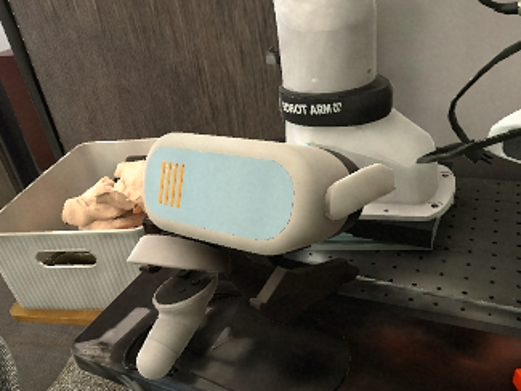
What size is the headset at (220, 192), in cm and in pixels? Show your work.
Real size ≈ 17.7 cm
Edges: (142, 184), (362, 208)
Size in the image = √((362 - 142)² + (208 - 184)²) = 221 px
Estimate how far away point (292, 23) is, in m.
0.492
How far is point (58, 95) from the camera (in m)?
1.360
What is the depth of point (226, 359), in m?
0.457
